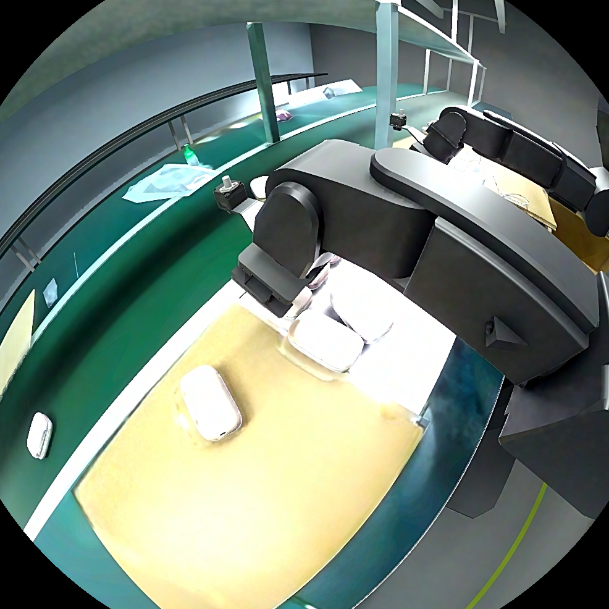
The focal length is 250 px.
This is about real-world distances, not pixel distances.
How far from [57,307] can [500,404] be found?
113.3cm

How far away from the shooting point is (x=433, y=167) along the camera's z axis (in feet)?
0.358

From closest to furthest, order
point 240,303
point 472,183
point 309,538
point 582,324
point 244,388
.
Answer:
point 582,324 < point 472,183 < point 309,538 < point 244,388 < point 240,303

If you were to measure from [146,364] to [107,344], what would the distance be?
0.439 feet

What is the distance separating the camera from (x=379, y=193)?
0.371ft

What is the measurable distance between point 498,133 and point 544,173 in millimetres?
106

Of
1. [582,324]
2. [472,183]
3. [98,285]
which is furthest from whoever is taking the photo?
[98,285]

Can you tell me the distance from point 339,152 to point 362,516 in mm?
351

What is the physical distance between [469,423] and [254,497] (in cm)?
28.8

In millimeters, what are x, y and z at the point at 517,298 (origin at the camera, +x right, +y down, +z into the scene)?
(96, -2, 84)

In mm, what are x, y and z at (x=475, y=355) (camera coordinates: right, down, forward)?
(254, 76, 305)

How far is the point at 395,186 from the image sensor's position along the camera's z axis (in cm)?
10.7

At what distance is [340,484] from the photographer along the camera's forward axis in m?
0.235

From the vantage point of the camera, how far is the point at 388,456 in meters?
0.247

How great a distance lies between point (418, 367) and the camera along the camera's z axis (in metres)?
0.308

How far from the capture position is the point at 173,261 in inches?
18.80

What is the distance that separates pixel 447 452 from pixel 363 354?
0.583 feet

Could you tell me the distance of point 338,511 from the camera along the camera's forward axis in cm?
21.7

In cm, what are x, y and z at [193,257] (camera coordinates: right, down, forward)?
(-22.9, -9.6, 47.5)

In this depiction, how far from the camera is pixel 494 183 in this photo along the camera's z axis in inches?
21.00

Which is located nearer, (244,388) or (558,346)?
(558,346)

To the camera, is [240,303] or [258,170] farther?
[258,170]
